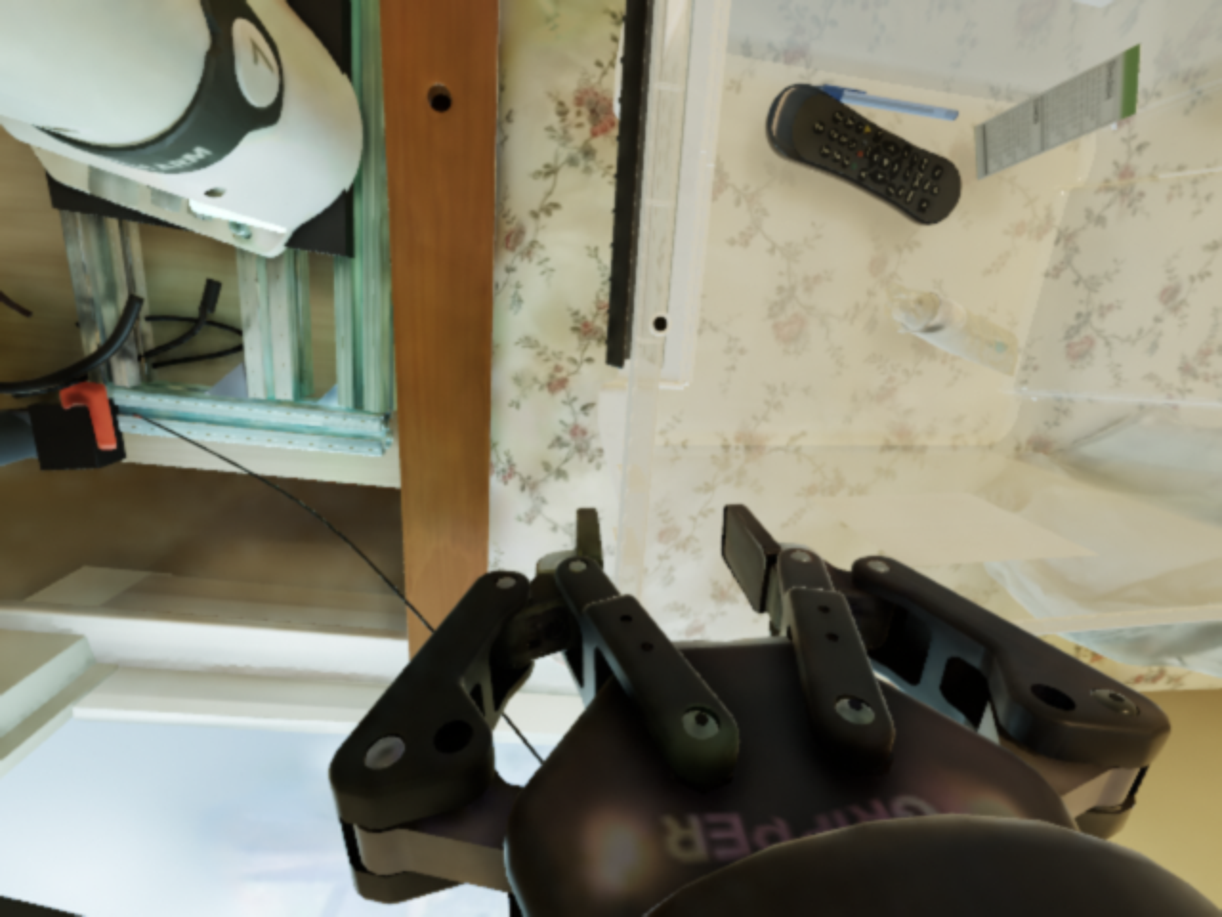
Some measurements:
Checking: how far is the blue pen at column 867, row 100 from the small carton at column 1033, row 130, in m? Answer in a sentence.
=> The actual distance between the blue pen at column 867, row 100 and the small carton at column 1033, row 130 is close to 0.140 meters.
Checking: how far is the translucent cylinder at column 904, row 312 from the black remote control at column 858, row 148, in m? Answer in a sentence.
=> The actual distance between the translucent cylinder at column 904, row 312 and the black remote control at column 858, row 148 is close to 0.145 meters.
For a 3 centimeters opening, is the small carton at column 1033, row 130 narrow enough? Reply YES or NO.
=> NO
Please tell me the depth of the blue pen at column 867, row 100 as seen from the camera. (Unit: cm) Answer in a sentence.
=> Relative to the camera, the blue pen at column 867, row 100 sits at a depth of 39.8 centimeters.
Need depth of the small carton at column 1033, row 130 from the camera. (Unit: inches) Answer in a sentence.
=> Along the camera's viewing axis, the small carton at column 1033, row 130 is 15.5 inches out.
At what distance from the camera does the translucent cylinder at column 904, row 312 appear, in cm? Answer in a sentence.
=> The estimated depth of the translucent cylinder at column 904, row 312 from the camera is 43.2 centimeters.
